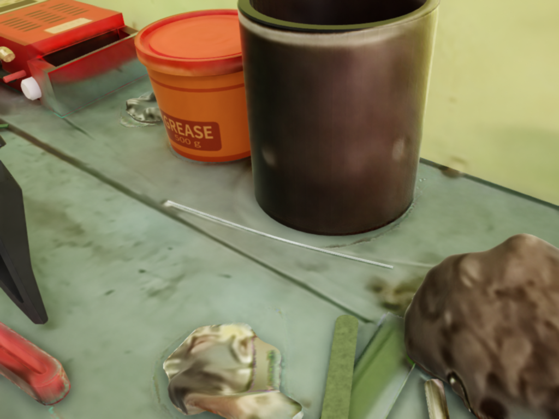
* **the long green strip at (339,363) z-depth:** 0.279 metres.
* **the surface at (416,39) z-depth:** 0.299 metres.
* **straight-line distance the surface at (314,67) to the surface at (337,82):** 0.015 metres.
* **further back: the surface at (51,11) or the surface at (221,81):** The surface at (51,11).
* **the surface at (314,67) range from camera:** 0.296 metres.
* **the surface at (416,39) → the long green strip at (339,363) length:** 0.181 metres.
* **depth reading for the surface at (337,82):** 0.299 metres.
